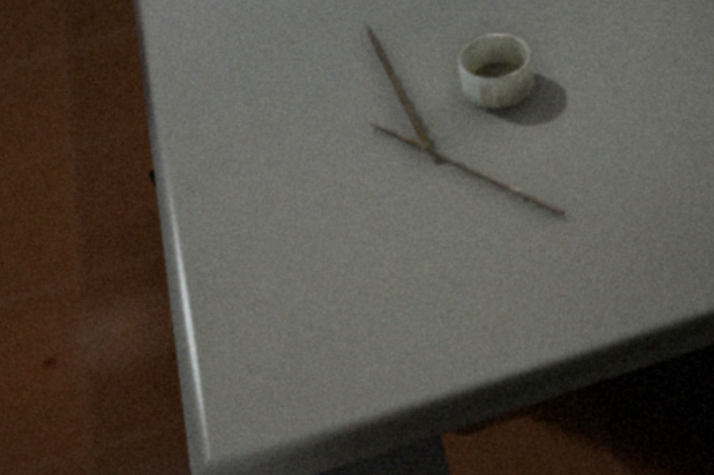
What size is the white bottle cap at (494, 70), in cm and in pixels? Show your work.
True size ≈ 3.1 cm
Endpoints: (459, 73), (531, 68)
Apparent size = √((531 - 459)² + (73 - 68)²) = 72 px
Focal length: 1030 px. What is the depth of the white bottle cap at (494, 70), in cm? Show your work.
Depth = focal length × true size / apparent size = 1030 × 3.1 / 72 = 44.3 cm
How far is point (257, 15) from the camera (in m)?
0.53
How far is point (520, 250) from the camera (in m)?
0.38
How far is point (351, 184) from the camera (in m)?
0.43
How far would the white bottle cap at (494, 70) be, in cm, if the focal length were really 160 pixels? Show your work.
Depth = focal length × true size / apparent size = 160 × 3.1 / 72 = 6.9 cm
